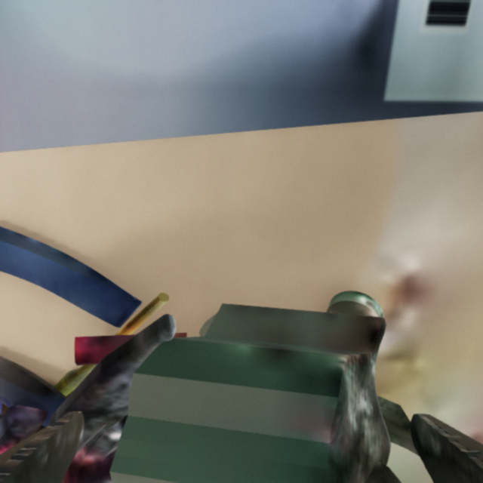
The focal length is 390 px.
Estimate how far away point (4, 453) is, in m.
0.07
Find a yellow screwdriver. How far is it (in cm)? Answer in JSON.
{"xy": [133, 324], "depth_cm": 13.9}
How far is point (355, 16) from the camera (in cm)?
10.7
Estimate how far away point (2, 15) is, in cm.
10.2
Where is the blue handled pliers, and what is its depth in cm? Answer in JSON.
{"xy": [15, 255], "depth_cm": 12.0}
